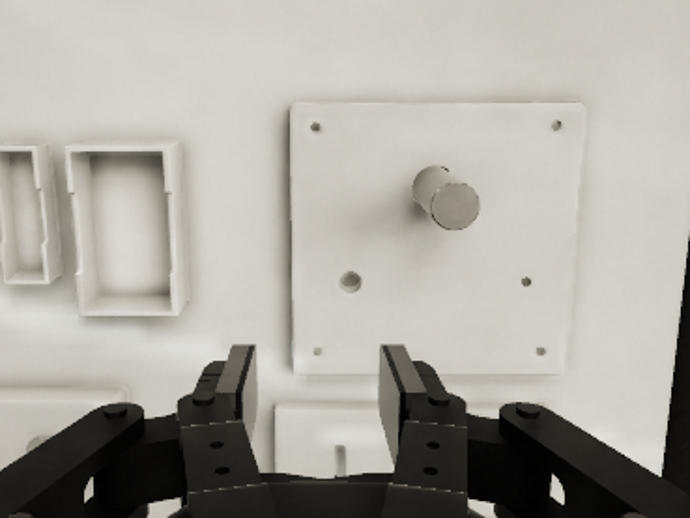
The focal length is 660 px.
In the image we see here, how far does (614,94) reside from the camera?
0.844 ft

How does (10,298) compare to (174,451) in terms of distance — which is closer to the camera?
(174,451)

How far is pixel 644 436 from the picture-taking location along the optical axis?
11.55 inches

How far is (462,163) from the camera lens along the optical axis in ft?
0.833

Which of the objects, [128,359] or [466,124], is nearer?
[466,124]

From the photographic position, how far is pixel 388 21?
9.75 inches

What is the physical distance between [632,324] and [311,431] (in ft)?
0.459

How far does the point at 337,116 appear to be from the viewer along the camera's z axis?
9.76 inches

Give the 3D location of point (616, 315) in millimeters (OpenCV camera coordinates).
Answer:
(111, 23, 279)

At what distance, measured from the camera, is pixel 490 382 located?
0.285 meters

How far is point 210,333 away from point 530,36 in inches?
6.81

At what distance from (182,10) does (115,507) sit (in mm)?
180

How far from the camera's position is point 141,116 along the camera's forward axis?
0.830ft

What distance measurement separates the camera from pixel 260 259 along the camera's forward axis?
0.269 m

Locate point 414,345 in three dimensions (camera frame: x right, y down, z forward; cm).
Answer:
(2.8, 3.5, 27.2)

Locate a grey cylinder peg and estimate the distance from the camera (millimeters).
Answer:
[444, 197], 215 millimeters

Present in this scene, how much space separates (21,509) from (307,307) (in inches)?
6.48

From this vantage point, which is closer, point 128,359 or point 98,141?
point 98,141
